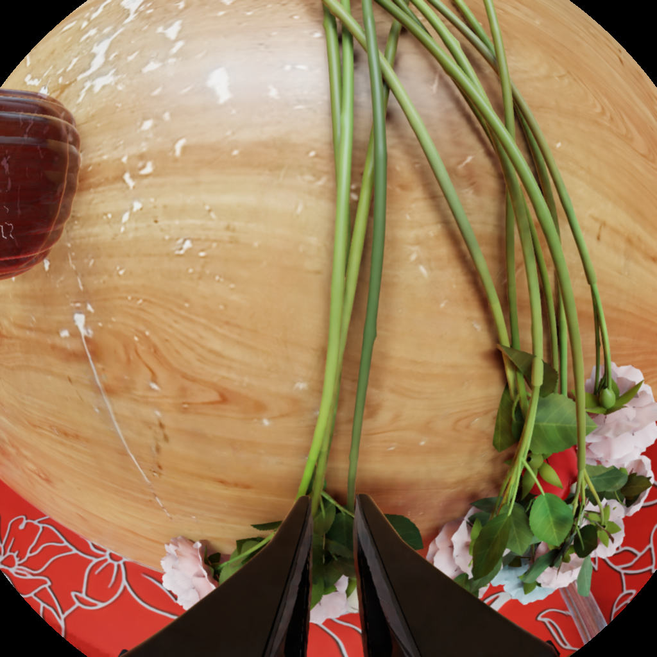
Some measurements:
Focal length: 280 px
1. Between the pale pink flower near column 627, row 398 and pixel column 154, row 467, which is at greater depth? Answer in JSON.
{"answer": "pixel column 154, row 467"}
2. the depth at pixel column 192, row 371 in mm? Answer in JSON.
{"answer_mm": 124}
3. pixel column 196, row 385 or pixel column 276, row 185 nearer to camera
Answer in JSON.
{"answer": "pixel column 276, row 185"}
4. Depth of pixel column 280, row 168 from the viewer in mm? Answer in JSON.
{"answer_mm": 96}
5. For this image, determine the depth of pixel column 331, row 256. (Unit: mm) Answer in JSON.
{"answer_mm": 109}
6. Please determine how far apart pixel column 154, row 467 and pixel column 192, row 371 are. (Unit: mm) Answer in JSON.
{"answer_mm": 95}
